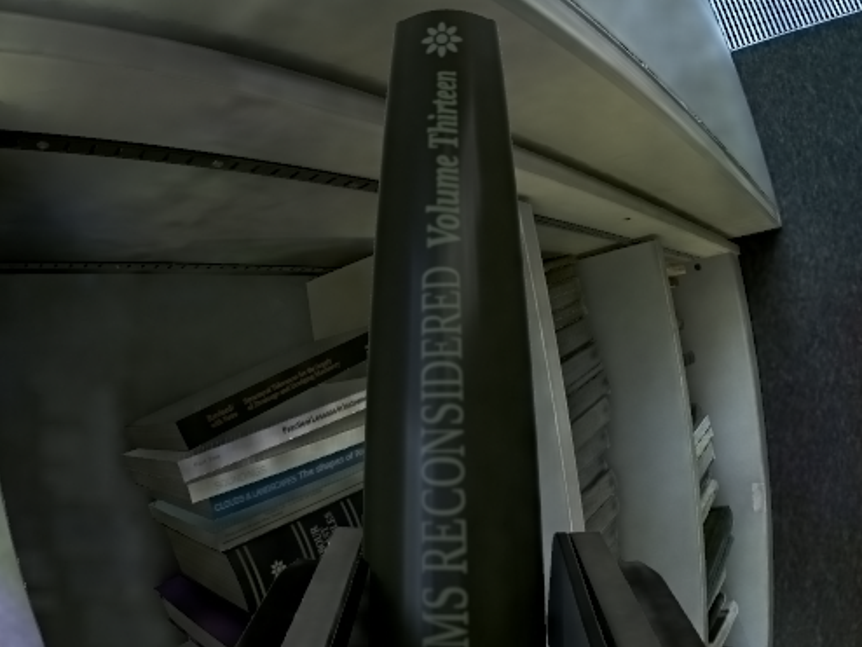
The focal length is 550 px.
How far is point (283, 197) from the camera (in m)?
0.359
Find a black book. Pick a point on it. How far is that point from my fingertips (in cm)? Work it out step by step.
Where the fingertips would meet: at (467, 582), depth ≈ 7.9 cm
Black book: at (433, 236), depth ≈ 8.2 cm
Forward = object depth − fingertip depth = 8.2 − 7.9 = 0.3 cm
Right of the fingertips ≈ -0.5 cm
Down from the fingertips ≈ -5.4 cm
Distance = √(forward² + right² + down²) = √(0.3² + (-0.5)² + (-5.4)²) = 5.4 cm
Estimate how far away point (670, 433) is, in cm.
68.5
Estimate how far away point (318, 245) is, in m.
0.501
